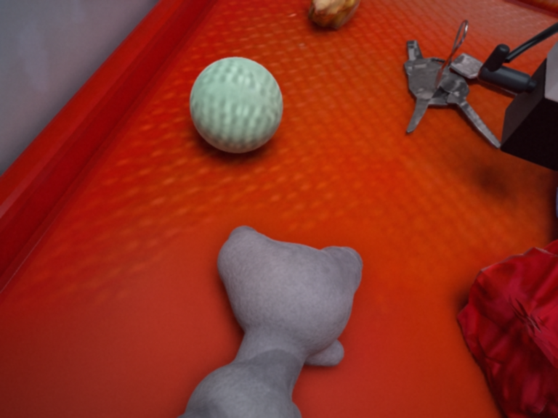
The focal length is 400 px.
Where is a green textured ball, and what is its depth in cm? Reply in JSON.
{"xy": [224, 119], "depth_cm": 16.3}
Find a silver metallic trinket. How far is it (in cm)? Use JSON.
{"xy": [426, 71], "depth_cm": 24.4}
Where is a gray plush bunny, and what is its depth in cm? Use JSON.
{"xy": [304, 292], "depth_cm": 12.6}
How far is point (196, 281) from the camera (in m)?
0.158
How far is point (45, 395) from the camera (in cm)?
13.0
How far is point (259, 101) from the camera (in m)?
0.164
